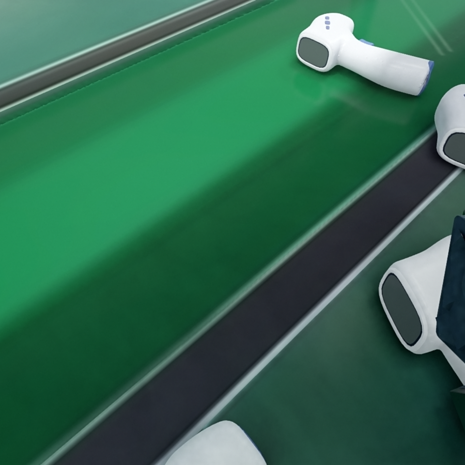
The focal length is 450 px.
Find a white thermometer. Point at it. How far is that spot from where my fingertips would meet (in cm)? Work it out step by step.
Where the fingertips would meet: pixel (179, 286), depth: about 7.6 cm
White thermometer: pixel (341, 47), depth: about 48.2 cm
Forward = object depth - fingertip depth = 48.2 - 7.6 = 40.6 cm
Right of the fingertips: about 16.6 cm
Down from the fingertips: about -20.7 cm
Straight-line distance = sqrt(forward^2 + right^2 + down^2) = sqrt(40.6^2 + 16.6^2 + (-20.7)^2) = 48.5 cm
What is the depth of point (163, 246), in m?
0.34
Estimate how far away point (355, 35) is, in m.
0.56
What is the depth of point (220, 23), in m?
0.59
